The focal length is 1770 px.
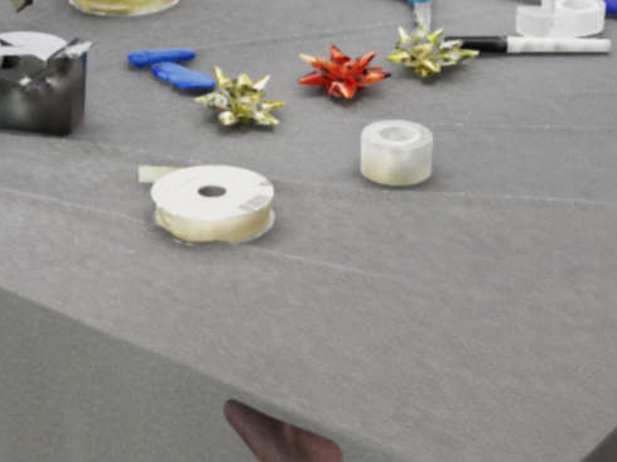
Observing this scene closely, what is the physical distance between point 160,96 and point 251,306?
334 mm

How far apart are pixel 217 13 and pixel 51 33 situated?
14.9 cm

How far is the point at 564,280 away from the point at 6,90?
44.2 cm

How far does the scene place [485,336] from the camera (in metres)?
1.065

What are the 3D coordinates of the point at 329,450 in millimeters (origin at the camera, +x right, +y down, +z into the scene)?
(12, 120, 978)

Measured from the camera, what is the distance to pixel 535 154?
1.296m

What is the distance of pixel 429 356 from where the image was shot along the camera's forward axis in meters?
1.044

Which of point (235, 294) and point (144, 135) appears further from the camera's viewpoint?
point (144, 135)

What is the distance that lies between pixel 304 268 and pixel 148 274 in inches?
3.92

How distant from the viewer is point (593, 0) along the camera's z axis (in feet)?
5.016

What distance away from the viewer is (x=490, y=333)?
1.068 meters

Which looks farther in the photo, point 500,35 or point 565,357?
point 500,35

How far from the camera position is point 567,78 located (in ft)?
4.679

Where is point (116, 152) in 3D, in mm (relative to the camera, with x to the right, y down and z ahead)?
(-139, -57, 1276)

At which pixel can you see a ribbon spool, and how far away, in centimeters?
(191, 215), 115.1 centimeters

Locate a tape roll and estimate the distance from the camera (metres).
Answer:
(401,155), 1.233 metres

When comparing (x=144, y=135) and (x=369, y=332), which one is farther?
(x=144, y=135)

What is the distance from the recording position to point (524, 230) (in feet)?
3.901

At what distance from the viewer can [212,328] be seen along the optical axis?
1.066 meters
